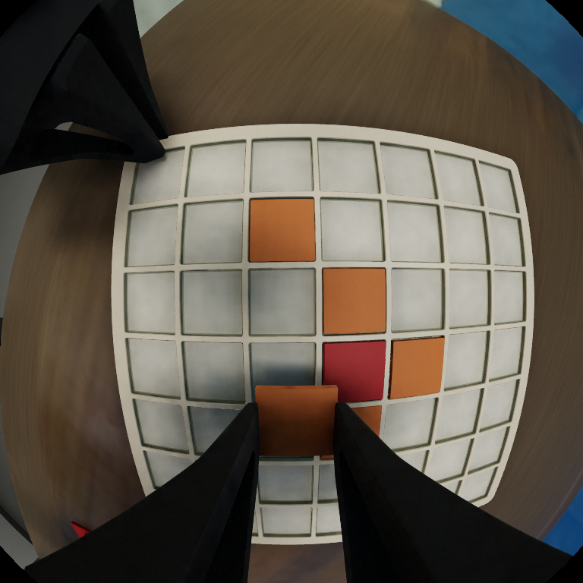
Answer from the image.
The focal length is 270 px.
**Distance of the orange square tile at pixel (287,430) relative to the red square tile at pixel (366,382)?**
I get 4 centimeters.

**What's the depth of the spot at (218,88) in this frame?**
Depth: 11 centimeters.

**Please compute the straight-line distance between the spot at (246,376) and the spot at (401,311).**
It's about 7 centimeters.

**need distance the spot at (241,423) to the spot at (455,165)**
The distance is about 14 centimeters.

**Need to know how much deeper the spot at (401,311) is than the spot at (241,423).**
The spot at (401,311) is farther by 5 centimeters.

**How far off is the red square tile at pixel (366,382) from whoever took this picture?**
The depth is 10 centimeters.

